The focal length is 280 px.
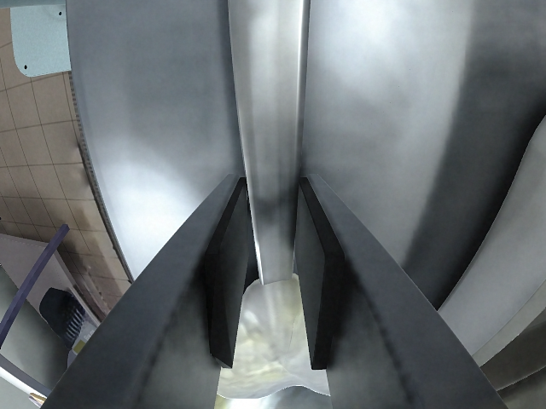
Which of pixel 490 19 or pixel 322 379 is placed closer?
pixel 490 19

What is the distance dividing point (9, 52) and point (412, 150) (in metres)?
1.463

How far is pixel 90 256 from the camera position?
4.588 ft

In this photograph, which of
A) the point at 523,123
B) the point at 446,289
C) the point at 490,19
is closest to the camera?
the point at 490,19

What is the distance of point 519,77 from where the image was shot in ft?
0.240

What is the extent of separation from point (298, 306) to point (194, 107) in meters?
0.085

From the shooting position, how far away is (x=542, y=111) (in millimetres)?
80

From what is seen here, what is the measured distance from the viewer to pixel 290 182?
0.083m

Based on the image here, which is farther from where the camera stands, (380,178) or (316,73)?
(380,178)

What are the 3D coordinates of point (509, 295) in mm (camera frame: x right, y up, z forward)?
(107, -41, 89)

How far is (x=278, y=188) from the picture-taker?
84 mm

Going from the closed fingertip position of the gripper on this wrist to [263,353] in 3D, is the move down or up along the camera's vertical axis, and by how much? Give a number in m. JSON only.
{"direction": "down", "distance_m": 0.066}

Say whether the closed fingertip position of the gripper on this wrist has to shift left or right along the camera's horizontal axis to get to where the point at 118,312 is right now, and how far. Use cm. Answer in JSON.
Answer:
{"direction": "left", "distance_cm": 1.7}

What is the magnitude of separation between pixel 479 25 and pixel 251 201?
0.338 ft

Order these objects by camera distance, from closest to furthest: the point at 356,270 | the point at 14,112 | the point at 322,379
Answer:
the point at 356,270
the point at 322,379
the point at 14,112

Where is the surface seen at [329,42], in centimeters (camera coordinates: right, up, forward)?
(1.7, 5.0, 7.4)

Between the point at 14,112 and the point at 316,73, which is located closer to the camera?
the point at 316,73

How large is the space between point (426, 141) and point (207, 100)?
81 millimetres

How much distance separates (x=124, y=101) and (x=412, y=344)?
10.3cm

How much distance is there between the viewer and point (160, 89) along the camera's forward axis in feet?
0.271

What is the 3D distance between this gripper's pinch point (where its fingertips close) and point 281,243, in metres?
0.010

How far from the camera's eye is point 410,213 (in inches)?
4.49

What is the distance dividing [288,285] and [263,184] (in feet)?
0.151

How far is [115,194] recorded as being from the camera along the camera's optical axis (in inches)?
4.25

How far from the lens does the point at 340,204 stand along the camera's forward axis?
60 millimetres

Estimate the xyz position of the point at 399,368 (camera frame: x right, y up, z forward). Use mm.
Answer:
(11, -14, 20)

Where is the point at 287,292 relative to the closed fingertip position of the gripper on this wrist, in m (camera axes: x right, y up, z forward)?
(0.006, -0.031, 0.013)
